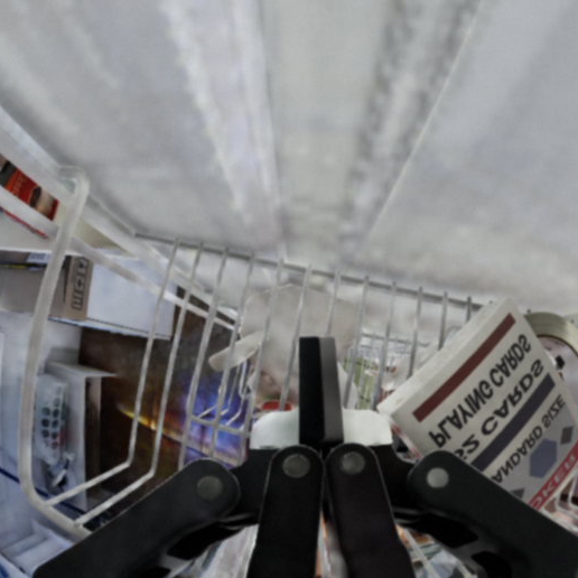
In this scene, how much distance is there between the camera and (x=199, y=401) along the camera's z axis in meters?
1.513

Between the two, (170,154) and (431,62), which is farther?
(170,154)

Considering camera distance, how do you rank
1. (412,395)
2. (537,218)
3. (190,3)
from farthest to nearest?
(412,395) → (537,218) → (190,3)

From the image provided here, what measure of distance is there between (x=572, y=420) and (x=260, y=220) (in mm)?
156

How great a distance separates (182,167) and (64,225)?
44 mm

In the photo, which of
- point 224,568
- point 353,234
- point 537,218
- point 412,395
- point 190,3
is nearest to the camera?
point 190,3

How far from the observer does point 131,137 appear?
0.069 meters

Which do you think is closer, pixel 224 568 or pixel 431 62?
pixel 431 62

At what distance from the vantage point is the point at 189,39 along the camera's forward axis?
0.039 meters

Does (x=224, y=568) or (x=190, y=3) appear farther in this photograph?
(x=224, y=568)

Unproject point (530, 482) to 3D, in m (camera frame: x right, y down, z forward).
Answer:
(0.092, 0.078, 0.079)

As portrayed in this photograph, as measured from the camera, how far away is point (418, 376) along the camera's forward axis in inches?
4.09

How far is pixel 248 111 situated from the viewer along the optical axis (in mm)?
61

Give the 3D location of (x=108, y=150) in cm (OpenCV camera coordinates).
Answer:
(-5.5, -4.1, 7.7)

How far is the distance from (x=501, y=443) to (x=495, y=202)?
84 millimetres

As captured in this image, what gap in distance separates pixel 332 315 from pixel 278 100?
9.4 cm

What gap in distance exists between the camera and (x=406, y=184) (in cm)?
7.2

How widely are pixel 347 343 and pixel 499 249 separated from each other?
175 mm

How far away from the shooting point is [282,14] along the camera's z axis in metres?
0.038

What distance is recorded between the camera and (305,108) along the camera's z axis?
6.2 cm

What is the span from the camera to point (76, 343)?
5.083 ft

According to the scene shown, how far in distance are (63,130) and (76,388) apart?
162.8 cm

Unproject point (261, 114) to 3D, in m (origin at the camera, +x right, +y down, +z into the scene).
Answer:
(-0.007, -0.040, 0.065)
